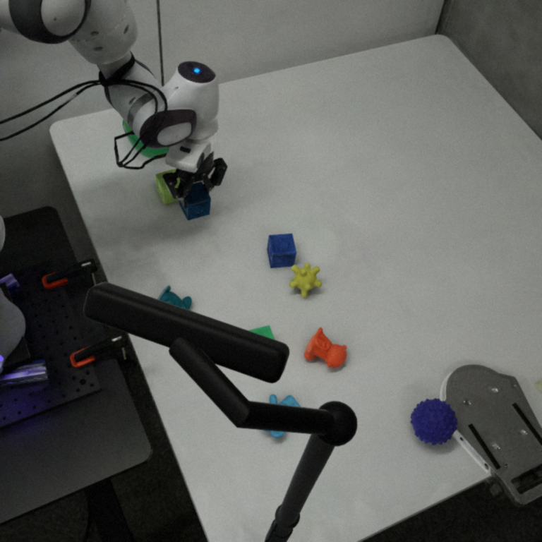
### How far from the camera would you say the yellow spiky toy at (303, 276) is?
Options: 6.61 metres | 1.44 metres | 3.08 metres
1.44 metres

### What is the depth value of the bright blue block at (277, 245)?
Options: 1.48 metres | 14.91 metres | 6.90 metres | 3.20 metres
1.48 metres

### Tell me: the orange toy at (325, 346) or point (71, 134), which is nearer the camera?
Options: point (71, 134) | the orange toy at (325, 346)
the orange toy at (325, 346)

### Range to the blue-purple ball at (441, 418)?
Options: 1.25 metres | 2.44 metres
1.25 metres

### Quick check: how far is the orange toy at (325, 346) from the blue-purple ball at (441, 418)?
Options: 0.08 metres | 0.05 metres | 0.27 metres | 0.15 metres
0.27 metres

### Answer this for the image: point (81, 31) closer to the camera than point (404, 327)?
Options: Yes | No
Yes

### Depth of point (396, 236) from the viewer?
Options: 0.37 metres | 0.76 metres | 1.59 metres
1.59 metres

